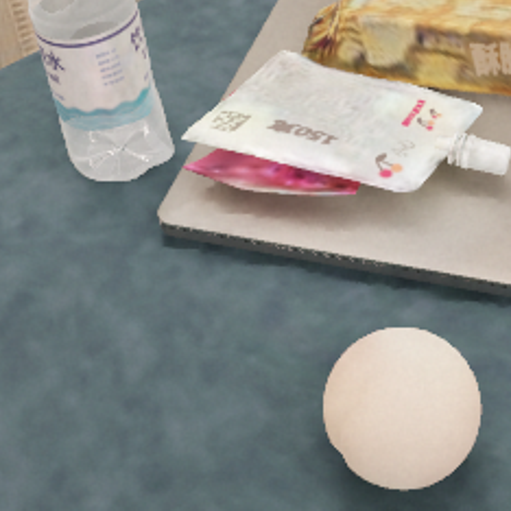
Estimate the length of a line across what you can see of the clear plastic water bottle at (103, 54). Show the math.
Physical size: about 5.3 cm
Edges: (46, 71), (146, 43)
Size in the image = sqrt((146 - 46)^2 + (71 - 43)^2) = 104 px
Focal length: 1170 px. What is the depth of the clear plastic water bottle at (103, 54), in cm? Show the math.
Distance = focal length * physical size / size in the image = 1170 * 5.3 / 104 = 59.6 cm
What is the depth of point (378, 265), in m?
0.57
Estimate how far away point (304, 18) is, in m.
0.73
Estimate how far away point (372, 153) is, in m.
0.58
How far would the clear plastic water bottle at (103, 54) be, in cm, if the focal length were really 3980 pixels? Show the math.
Distance = focal length * physical size / size in the image = 3980 * 5.3 / 104 = 202.8 cm
